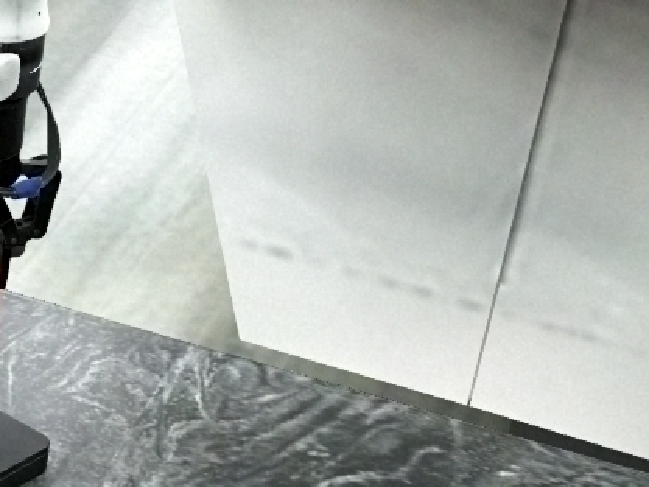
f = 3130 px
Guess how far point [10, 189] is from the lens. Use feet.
7.6
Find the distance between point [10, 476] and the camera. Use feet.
8.1
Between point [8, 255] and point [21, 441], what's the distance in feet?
0.6
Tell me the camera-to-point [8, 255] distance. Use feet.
7.8
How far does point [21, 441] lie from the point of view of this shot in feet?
8.2
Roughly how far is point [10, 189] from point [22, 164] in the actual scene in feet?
0.2
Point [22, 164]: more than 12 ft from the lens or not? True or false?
False
